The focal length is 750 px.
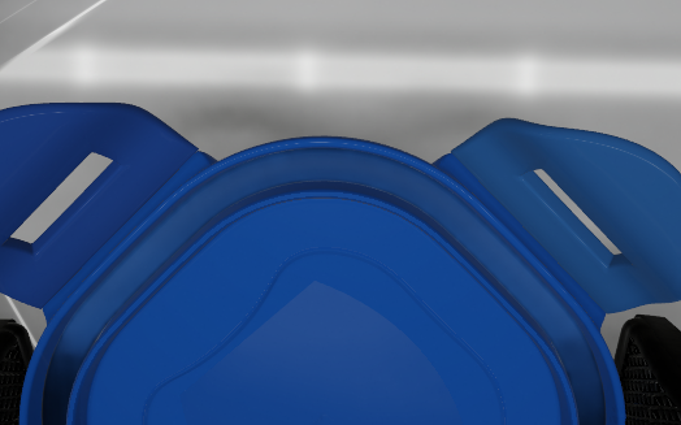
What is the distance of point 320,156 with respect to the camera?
10.5cm

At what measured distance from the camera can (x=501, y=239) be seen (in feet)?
0.352

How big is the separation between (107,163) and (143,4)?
0.110 feet

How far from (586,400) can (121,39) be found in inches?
4.33

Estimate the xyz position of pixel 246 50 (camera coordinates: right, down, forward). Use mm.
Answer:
(-19, -33, 152)

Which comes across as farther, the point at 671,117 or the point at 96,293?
the point at 671,117

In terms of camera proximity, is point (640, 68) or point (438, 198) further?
point (640, 68)

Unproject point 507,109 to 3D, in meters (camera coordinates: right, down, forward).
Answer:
(0.034, -0.021, 0.154)

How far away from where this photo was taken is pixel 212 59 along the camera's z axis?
0.153 m

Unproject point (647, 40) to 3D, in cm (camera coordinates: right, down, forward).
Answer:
(6.2, -3.5, 15.0)

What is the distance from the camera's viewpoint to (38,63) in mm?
154

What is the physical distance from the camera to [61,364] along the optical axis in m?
0.112

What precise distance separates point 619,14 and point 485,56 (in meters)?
0.028

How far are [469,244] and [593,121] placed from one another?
62 millimetres

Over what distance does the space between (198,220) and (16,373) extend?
0.114 ft

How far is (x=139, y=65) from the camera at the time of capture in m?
0.153

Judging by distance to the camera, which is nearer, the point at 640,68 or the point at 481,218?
the point at 481,218

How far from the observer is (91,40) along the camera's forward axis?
0.152 meters

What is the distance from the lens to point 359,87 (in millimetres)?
153

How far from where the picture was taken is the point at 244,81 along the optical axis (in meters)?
0.154

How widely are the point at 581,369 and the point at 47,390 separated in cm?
7.9
